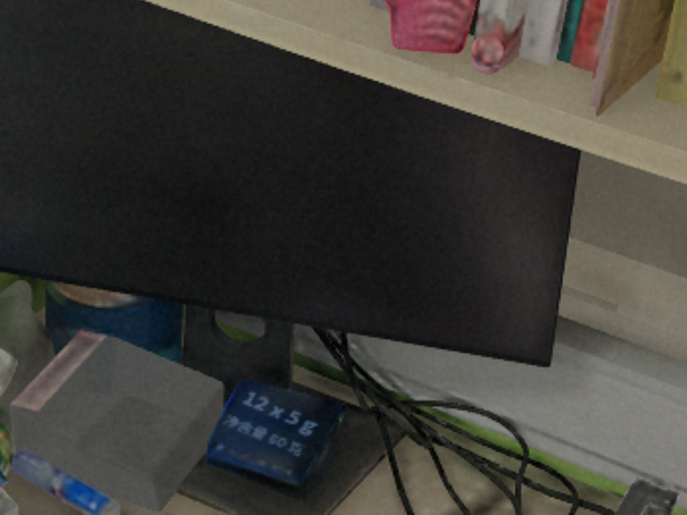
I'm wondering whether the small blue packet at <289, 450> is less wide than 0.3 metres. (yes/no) yes
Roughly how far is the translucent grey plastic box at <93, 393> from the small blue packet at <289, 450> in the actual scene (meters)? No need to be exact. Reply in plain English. The direct distance between the translucent grey plastic box at <93, 393> and the small blue packet at <289, 450> works out to 0.2 metres.
